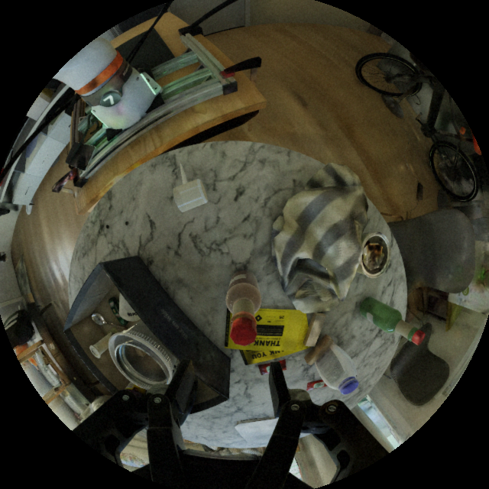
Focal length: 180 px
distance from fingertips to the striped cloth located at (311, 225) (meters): 0.214
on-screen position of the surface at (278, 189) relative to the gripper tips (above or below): above
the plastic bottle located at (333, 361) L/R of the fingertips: right
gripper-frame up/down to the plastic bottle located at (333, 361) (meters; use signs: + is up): -0.152
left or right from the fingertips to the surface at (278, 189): right
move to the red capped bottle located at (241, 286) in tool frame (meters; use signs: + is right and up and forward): (0.006, 0.029, 0.115)
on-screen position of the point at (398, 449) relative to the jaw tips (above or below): below
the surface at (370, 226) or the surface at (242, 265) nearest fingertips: surface at (242, 265)
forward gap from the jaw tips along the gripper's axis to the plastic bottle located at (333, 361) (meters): 0.146
